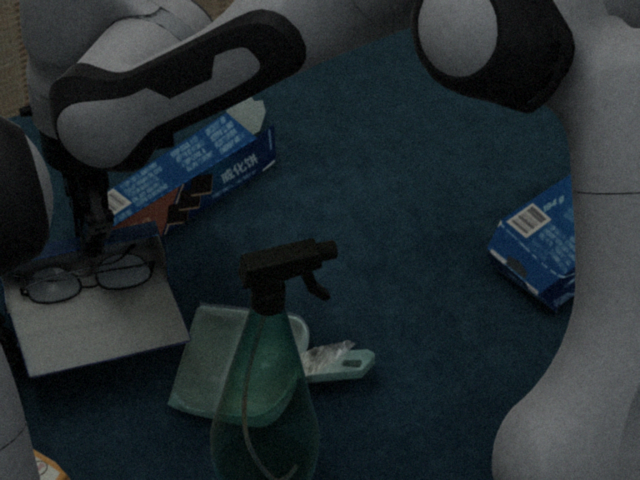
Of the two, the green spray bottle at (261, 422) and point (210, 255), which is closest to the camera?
The green spray bottle at (261, 422).
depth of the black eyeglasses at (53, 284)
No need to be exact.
Approximately 176 centimeters.
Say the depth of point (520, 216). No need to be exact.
Approximately 186 centimeters.
